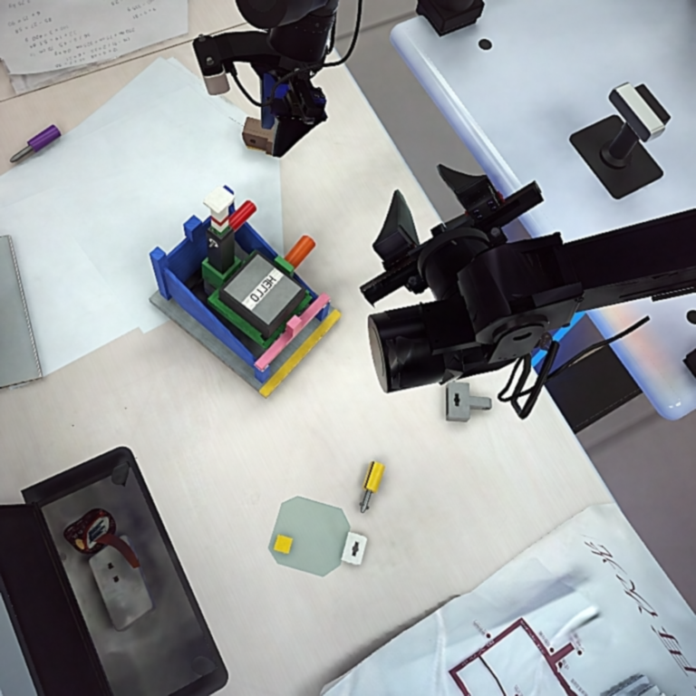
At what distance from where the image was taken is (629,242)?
1.657 feet

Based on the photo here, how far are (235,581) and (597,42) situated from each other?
881 millimetres

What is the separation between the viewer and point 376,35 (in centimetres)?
202.2

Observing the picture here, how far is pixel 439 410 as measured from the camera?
2.889 feet

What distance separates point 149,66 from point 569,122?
561 mm

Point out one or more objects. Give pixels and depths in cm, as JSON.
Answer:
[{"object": "cradle", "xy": [244, 325], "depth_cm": 82.3}, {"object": "tie bar", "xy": [299, 325], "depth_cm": 82.4}, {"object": "orange cylinder", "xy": [294, 259], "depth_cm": 84.0}, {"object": "pole", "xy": [220, 220], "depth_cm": 73.4}, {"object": "square black box", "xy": [264, 304], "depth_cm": 81.0}, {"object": "pane", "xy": [314, 536], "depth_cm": 80.9}]

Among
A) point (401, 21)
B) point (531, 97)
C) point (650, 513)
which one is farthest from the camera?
point (401, 21)

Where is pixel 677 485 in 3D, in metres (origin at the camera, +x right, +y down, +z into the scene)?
(0.706, 0.294, 1.667)

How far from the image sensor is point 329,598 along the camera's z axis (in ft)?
2.609

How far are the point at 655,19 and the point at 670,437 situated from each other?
919 mm

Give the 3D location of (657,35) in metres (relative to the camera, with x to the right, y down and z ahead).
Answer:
(0.448, -0.452, 1.126)

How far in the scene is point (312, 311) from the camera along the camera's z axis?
2.773 ft

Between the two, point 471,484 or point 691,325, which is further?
point 691,325

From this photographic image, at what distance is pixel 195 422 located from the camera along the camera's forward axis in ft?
2.775

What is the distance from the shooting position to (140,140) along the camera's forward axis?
96.6 centimetres

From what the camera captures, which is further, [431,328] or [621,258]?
[431,328]

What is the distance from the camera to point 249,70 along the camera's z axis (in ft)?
3.356

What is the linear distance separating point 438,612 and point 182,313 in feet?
1.392
